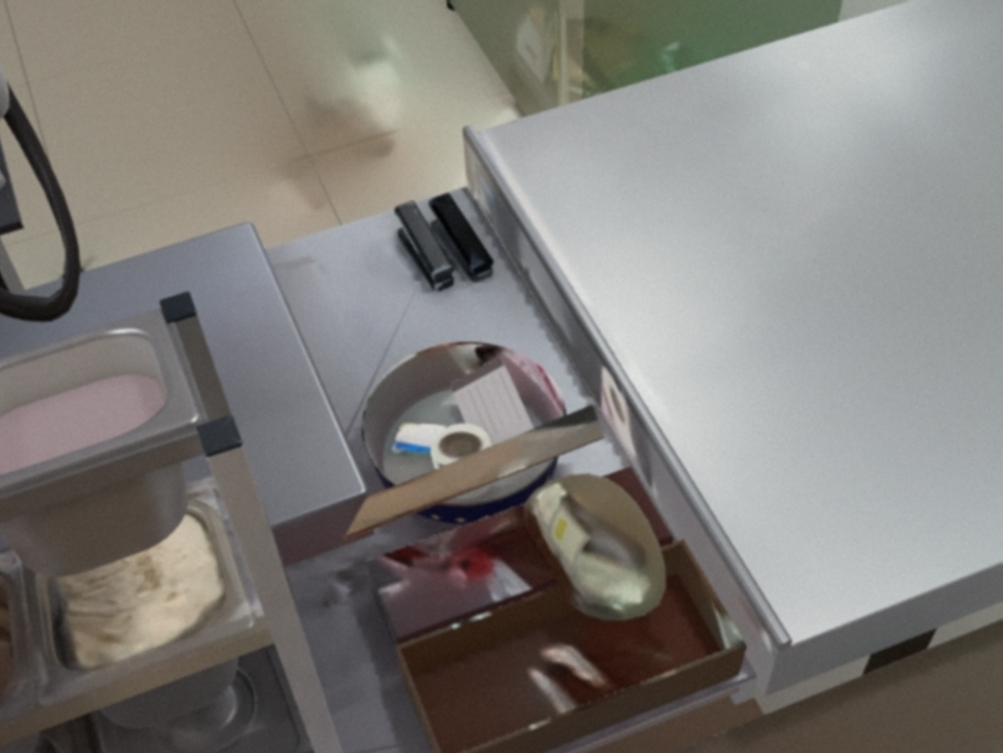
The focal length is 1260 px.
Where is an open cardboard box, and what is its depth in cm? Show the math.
Pixel: (477, 687)
Edge pixels: (400, 675), (695, 558)
Size in the image = √((695 - 400)² + (675 - 558)²) = 317 px
Real size ≈ 28.4 cm
Distance = focal length × real size / size in the image = 1260 × 28.4 / 317 = 112.9 cm
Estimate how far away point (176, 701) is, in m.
0.963
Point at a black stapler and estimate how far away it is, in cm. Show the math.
Pixel: (451, 224)
Edge pixels: (432, 198), (485, 278)
Size in the image = √((485 - 432)² + (278 - 198)²) = 96 px
Real size ≈ 11.5 cm
Distance = focal length × real size / size in the image = 1260 × 11.5 / 96 = 150.9 cm
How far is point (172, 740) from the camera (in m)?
1.103
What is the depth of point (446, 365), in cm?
131.2
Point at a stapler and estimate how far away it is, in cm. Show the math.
Pixel: (411, 231)
Edge pixels: (397, 205), (447, 288)
Size in the image = √((447 - 397)² + (288 - 205)²) = 97 px
Real size ≈ 11.5 cm
Distance = focal length × real size / size in the image = 1260 × 11.5 / 97 = 149.4 cm
